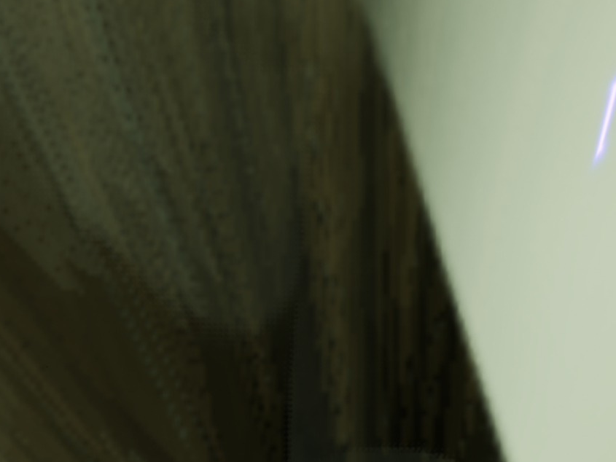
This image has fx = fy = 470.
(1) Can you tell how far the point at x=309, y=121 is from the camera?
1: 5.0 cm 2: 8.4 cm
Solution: 2
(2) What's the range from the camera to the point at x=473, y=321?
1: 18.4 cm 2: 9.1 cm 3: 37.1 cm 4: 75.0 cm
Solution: 2
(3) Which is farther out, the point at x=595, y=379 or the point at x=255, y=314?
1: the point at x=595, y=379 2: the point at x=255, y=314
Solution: 2
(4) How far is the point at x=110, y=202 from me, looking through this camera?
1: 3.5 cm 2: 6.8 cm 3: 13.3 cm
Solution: 2
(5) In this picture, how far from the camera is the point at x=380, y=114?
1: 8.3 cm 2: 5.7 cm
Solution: 1
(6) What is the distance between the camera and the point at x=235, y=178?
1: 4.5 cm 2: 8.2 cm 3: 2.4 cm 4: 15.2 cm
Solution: 2
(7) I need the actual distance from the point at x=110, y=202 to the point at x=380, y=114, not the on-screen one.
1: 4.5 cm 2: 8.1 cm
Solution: 1
